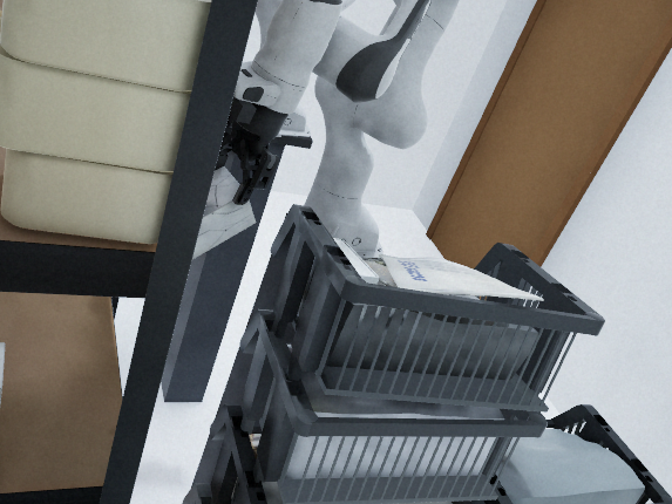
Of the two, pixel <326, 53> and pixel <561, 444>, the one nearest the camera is pixel <326, 53>.
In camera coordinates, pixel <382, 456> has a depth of 1.070 m.
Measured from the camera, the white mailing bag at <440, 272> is 1.094 m away.
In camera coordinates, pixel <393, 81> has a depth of 1.342 m.
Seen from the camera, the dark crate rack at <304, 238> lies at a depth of 1.009 m.
